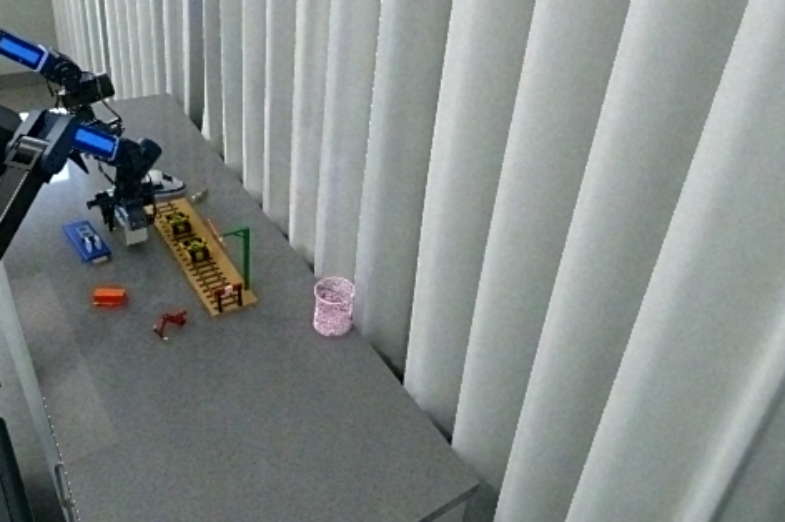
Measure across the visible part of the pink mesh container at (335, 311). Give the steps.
Physical size ≈ 13.1 cm
Endpoints: (335, 275), (335, 335)
Size in the image = 335 − 275 = 60 px
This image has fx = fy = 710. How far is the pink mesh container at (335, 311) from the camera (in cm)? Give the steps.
Distance from the camera = focal length × physical size ÷ size in the image = 710 × 13.1 ÷ 60 = 155.0 cm
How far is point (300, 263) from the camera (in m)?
1.782
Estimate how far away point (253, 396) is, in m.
1.403
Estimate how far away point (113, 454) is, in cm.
125.0
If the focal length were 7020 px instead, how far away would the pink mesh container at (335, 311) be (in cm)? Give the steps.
Distance from the camera = focal length × physical size ÷ size in the image = 7020 × 13.1 ÷ 60 = 1532.7 cm
